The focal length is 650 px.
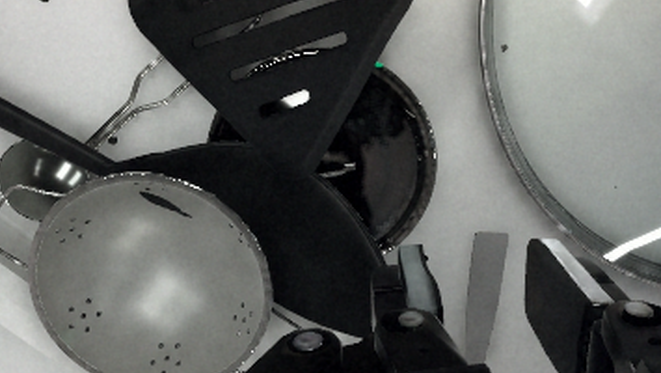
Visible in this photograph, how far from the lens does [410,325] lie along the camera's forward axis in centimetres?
11.4

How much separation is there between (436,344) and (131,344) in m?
0.212

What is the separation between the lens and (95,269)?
0.286 meters

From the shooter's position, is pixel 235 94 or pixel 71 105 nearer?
pixel 235 94

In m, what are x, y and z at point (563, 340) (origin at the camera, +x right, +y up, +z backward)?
(0.049, -0.032, -0.135)

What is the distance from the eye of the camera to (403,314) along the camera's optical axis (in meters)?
0.118

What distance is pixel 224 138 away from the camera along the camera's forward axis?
10.95 inches

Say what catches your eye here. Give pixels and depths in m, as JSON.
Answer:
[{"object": "steel colander", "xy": [123, 241], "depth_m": 0.289}, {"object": "black spatula", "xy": [341, 79], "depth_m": 0.225}]

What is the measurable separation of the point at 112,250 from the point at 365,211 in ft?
0.370

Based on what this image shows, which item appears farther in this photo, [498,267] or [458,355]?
[498,267]

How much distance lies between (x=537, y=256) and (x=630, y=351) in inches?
1.94

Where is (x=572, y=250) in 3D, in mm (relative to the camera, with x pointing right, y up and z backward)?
(110, -29, -294)

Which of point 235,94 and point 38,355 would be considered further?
point 38,355

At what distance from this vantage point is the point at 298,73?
233mm

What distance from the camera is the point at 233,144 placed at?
9.80 inches

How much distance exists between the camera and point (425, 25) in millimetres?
268

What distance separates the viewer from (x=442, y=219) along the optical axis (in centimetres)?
29.1

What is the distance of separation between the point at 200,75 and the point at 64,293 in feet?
0.360
